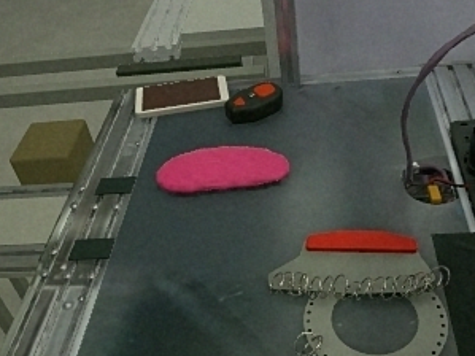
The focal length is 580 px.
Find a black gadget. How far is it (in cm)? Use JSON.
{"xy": [259, 107], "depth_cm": 85.2}
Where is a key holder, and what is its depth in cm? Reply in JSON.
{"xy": [359, 264], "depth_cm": 62.8}
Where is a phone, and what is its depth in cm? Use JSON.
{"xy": [199, 99], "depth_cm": 91.4}
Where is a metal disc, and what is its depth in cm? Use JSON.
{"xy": [426, 315], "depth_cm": 57.3}
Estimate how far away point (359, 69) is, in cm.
95.7
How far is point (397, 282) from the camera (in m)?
0.604
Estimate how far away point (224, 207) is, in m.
0.734
